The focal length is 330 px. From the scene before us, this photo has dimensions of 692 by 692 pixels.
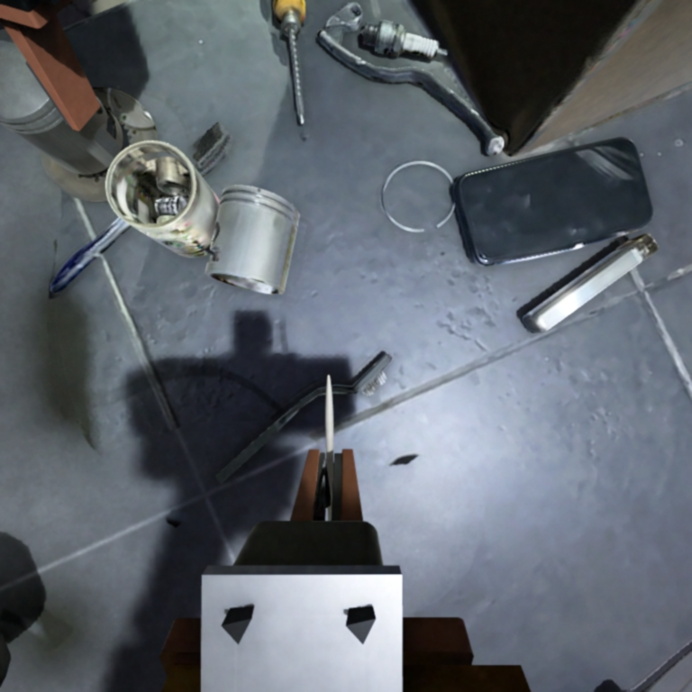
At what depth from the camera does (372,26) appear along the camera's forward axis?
0.265m

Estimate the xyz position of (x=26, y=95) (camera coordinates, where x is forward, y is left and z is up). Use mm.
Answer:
(196, 190, 149)

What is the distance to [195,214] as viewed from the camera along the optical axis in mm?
216

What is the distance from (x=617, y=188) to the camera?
26.8 cm

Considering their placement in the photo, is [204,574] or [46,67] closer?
[204,574]

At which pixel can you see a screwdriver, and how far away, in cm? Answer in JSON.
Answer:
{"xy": [292, 13], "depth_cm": 26.3}

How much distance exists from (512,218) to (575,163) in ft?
0.228

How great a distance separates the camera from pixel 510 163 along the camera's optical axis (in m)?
0.268

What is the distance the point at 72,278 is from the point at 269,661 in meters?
0.321

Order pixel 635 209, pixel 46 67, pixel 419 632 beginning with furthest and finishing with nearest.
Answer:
pixel 635 209, pixel 46 67, pixel 419 632

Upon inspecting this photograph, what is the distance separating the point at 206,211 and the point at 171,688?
0.237 meters

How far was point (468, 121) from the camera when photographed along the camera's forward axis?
276 millimetres

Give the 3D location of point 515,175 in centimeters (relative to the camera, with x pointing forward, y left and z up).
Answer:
(26.7, -13.8, 13.9)

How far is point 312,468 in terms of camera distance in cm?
11.9

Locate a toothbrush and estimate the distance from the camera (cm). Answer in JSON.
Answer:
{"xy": [78, 264], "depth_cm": 26.2}

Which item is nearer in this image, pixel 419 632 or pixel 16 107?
pixel 419 632

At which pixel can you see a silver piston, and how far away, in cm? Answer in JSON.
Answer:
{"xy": [242, 233], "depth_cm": 21.7}

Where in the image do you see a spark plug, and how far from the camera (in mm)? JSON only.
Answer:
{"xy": [371, 34], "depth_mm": 266}

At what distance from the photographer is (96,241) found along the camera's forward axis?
26.2cm

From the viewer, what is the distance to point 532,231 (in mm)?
266

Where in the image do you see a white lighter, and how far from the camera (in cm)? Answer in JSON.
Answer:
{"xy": [602, 271], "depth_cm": 25.7}

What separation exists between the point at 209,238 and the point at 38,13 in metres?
0.126

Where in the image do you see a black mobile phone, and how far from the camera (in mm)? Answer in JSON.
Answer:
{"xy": [576, 194], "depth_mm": 268}
